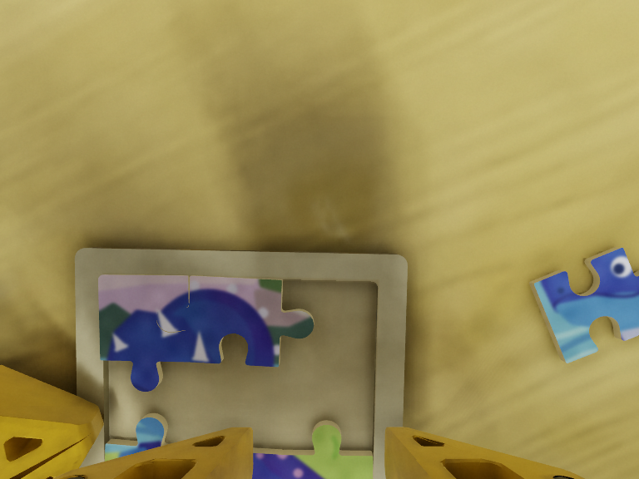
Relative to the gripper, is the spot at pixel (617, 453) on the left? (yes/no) no
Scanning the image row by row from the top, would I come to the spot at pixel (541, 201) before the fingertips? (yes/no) Yes.
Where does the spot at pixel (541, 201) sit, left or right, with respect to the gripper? Right, that's it.
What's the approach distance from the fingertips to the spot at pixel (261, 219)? 2.0 cm from the fingertips.
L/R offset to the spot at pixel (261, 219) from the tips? That's 1.9 cm left.
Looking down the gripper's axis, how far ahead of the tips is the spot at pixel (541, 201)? Still 1.7 cm.
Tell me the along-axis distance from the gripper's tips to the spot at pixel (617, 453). 1.7 cm.
